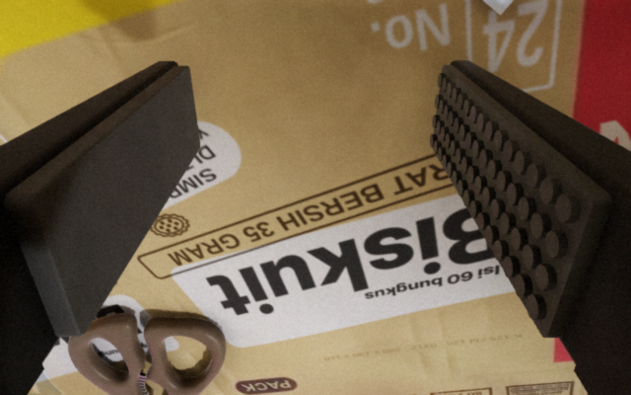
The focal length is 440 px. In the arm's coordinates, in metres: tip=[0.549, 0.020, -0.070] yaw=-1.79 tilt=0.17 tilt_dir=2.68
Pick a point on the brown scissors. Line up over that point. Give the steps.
Brown scissors: pixel (123, 337)
Going straight down, the gripper lands at: (319, 57)
Gap right in the picture ≈ -0.099 m
Gap up in the picture ≈ -0.144 m
Picture right, in the arm's axes = (cos(yaw), sin(yaw)) = (cos(-1.79), sin(-1.79)) = (-0.217, -0.976)
Picture up, in the arm's axes = (-sin(yaw), cos(yaw)) = (0.976, -0.217)
Move = gap right × picture right + gap up × picture up = -0.099 × (-0.217, -0.976) + (-0.144) × (0.976, -0.217) = (-0.119, 0.128) m
New position = tip + move = (0.549, 0.020) + (-0.119, 0.128) = (0.430, 0.148) m
Distance to move = √((-0.119)² + 0.128²) = 0.175 m
Already lined up (within 0.02 m)? 0.175 ≥ 0.02, so no
